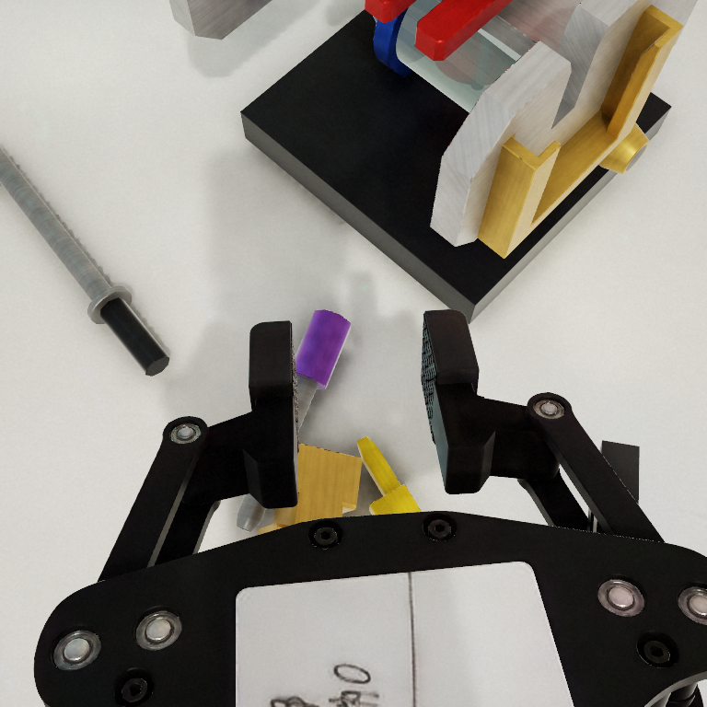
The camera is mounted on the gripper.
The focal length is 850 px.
Which way is the bar, left or right of the gripper jaws?
Left, I think.

Say whether the arm needs to shift left or right to align with pixel (539, 39).
Right.

Would the bar remain out ahead of the end effector after it moves 200 mm forward?
nope

Determine if the end effector, advanced 440 mm along its pointing direction, would still be short of pixel (257, 76).
nope

With a tolerance of 17 mm, is the gripper pointed at pixel (257, 76)?
nope

teleop check: sideways distance from claw to pixel (581, 168)?
66 mm right, approximately.

